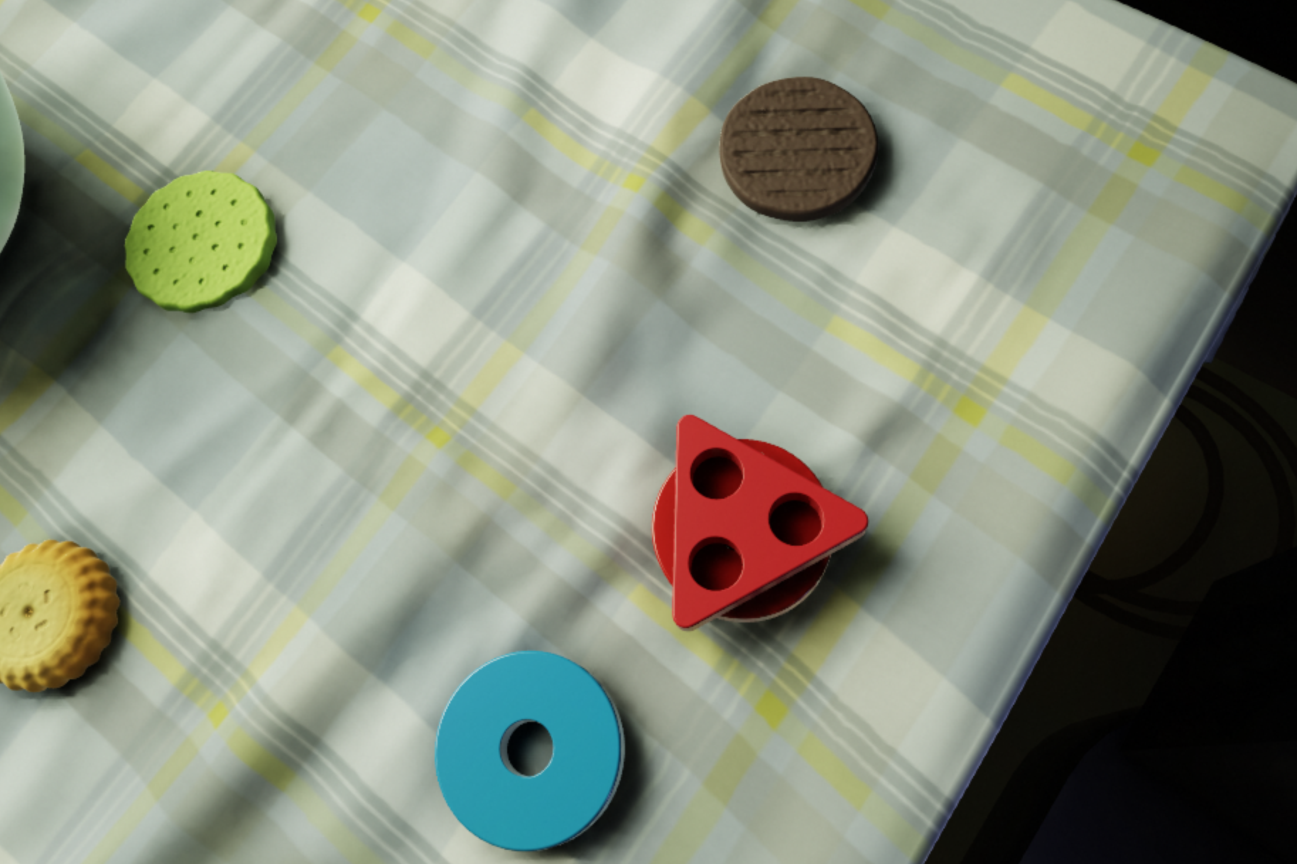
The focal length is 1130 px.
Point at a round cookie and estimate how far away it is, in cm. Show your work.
Position in the image: (44, 584)
Opposite edges: (44, 688), (48, 540)
Apparent span = √((48 − 44)² + (688 − 540)²) = 148 px
Actual span ≈ 3.8 cm
Depth = focal length × actual span ÷ apparent span = 1130 × 3.8 ÷ 148 = 29.0 cm
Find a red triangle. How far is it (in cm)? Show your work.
Position in the image: (743, 532)
Opposite edges: (675, 522), (866, 527)
Apparent span = √((866 − 675)² + (527 − 522)²) = 191 px
Actual span ≈ 4.5 cm
Depth = focal length × actual span ÷ apparent span = 1130 × 4.5 ÷ 191 = 26.6 cm
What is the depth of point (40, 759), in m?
0.286
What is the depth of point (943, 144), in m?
0.317
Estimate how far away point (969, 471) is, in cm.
28.3
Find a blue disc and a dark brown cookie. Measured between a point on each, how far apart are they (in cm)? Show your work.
Blue disc: pixel (591, 719), depth ≈ 26.7 cm
Dark brown cookie: pixel (799, 152), depth ≈ 31.5 cm
Gap in the image plane ≈ 15.4 cm
Depth gap = 31.5 − 26.7 = 4.8 cm
Total distance = √(gap in the image plane² + depth gap²) = √(15.4² + 4.8²) = 16.1 cm
